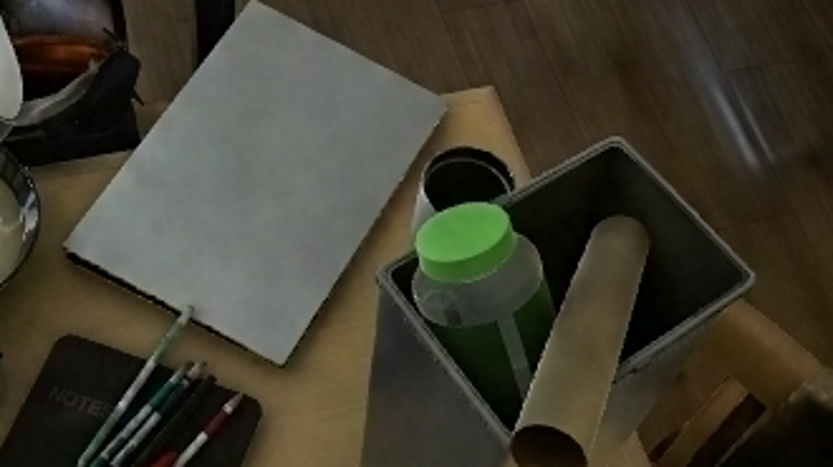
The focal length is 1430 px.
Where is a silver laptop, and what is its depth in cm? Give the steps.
Position in the image: (294, 157)
Opposite edges: (159, 118), (360, 245)
Apparent size = √((360 - 159)² + (245 - 118)²) = 238 px
Actual size ≈ 23.0 cm
Distance from the camera = focal length · actual size / apparent size = 1430 · 23.0 / 238 = 138.2 cm
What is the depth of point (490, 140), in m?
1.442
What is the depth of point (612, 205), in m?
1.053
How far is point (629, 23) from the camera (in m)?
2.566
